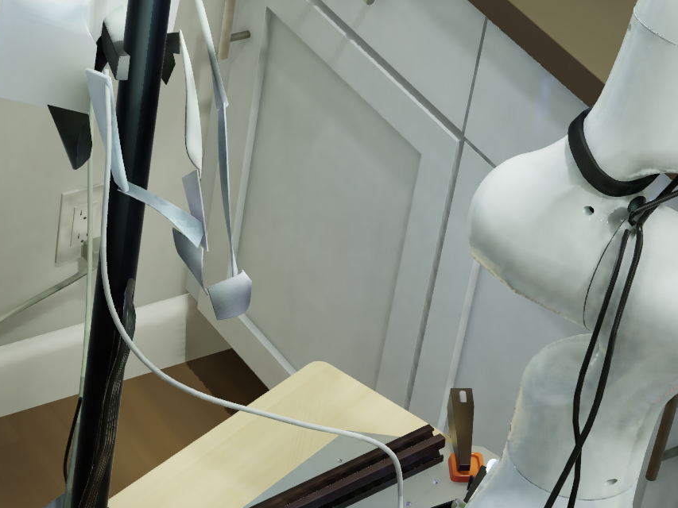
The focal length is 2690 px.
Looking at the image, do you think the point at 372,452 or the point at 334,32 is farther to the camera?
the point at 334,32

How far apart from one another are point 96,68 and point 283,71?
4.337ft

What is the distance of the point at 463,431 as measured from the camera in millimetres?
2402

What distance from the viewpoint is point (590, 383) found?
2.055m

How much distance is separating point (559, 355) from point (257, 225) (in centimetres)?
138.6

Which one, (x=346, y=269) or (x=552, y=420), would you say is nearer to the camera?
(x=552, y=420)

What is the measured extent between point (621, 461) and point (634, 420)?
0.158 feet

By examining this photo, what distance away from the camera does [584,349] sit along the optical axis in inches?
82.87

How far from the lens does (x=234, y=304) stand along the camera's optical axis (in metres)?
2.021

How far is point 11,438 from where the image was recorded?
11.670 ft

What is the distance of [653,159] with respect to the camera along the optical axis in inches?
77.35

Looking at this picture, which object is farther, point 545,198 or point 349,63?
point 349,63

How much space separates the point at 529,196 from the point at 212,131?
1.526 m

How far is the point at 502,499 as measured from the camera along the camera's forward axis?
7.071 ft

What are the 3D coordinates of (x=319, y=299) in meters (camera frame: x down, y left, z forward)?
(0.057, 0.024, 3.375)

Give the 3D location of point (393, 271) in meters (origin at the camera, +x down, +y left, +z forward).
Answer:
(0.021, -0.065, 3.214)

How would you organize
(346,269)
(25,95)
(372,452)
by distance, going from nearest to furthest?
(25,95), (372,452), (346,269)

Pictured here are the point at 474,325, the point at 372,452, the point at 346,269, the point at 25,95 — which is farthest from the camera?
the point at 346,269

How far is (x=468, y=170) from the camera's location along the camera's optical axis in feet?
9.872

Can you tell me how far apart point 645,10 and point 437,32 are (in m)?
1.055

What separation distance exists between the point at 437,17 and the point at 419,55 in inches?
2.56

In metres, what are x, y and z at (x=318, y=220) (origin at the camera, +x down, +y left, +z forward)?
(-0.042, 0.026, 3.331)

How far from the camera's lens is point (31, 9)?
1.952 metres
